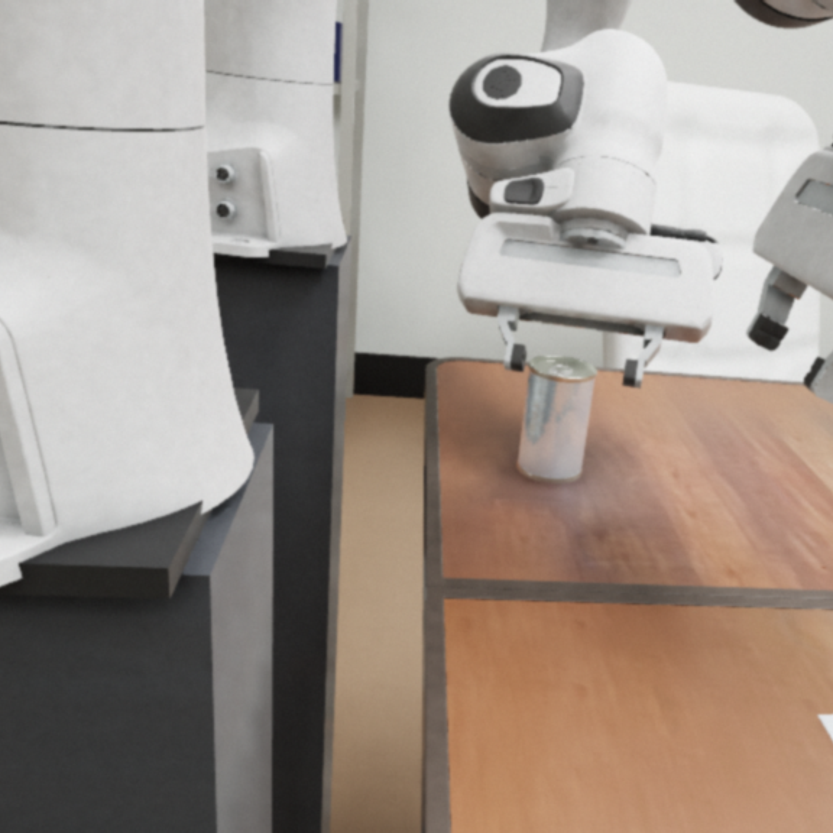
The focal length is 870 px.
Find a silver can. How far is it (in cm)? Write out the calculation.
Position in the image: (550, 417)
Edges: (549, 482), (564, 356)
Apparent size = √((564 - 549)² + (482 - 356)²) = 127 px
Actual size ≈ 10.3 cm
Distance = focal length × actual size / apparent size = 870 × 10.3 / 127 = 70.6 cm
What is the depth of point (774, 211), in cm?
56.0
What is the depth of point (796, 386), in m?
0.99
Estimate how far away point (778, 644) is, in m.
0.52
